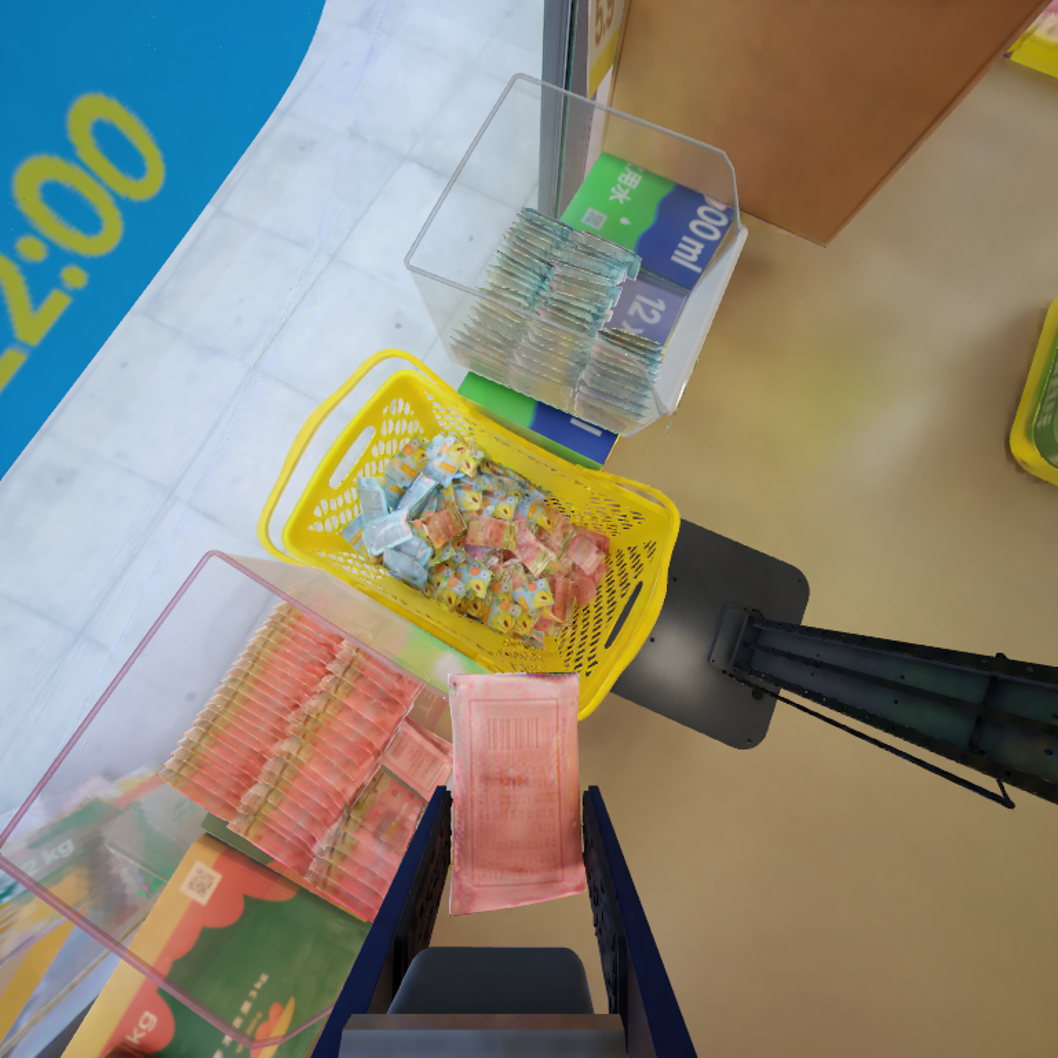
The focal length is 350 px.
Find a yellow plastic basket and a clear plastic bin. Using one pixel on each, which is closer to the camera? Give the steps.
Yellow plastic basket: pixel (644, 613), depth ≈ 43.9 cm
Clear plastic bin: pixel (606, 177), depth ≈ 39.9 cm
Compare the depths: 39.9 < 43.9
Answer: clear plastic bin
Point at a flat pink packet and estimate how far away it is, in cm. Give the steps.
Position in the image: (515, 715)
Opposite edges: (513, 673), (518, 906)
Size in pixels = √((518 - 513)² + (906 - 673)²) = 233 px
Actual size ≈ 8.0 cm
Depth = focal length × actual size / size in pixels = 350 × 8.0 / 233 = 12.0 cm
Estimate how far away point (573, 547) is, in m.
0.66
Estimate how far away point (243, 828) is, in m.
0.33
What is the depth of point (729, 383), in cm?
144.9
